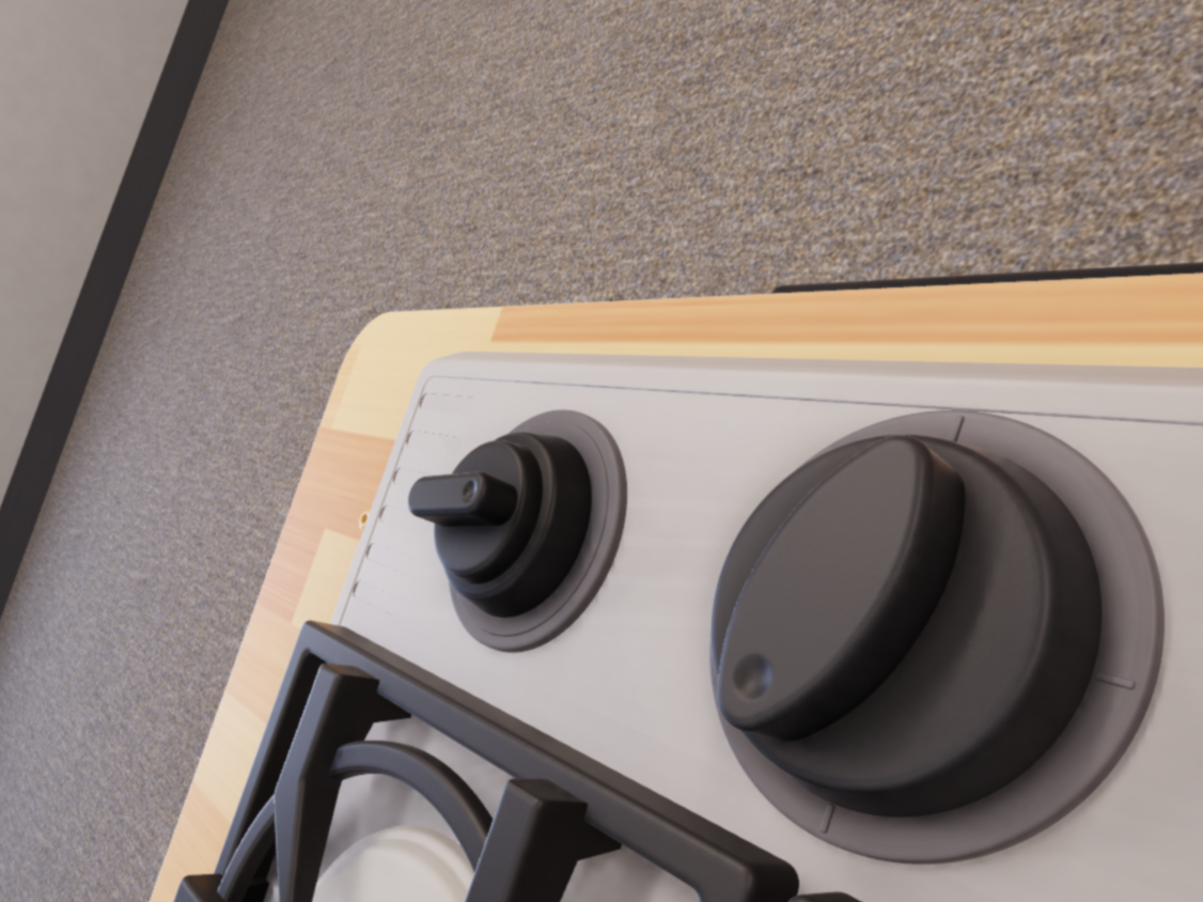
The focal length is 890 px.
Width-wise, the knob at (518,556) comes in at three centimetres.
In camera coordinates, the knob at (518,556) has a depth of sixteen centimetres.
